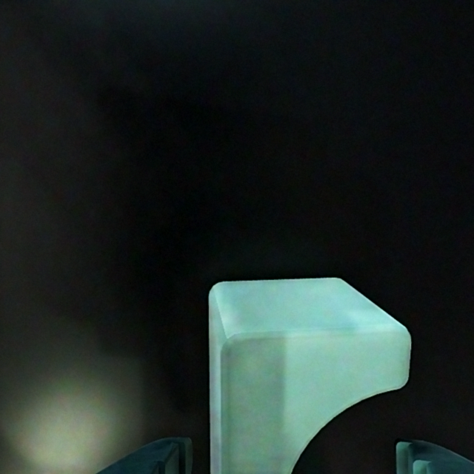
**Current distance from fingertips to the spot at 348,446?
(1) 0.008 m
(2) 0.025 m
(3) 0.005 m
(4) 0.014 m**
2

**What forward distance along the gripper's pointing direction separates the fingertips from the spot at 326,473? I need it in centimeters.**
1.2 cm

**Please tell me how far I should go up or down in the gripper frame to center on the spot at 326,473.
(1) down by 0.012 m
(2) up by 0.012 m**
1

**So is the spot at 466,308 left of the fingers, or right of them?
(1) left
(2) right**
2

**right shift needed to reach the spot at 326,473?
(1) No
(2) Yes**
2

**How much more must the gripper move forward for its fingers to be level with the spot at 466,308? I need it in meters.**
0.008 m

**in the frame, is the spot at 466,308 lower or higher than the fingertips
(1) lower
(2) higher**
2

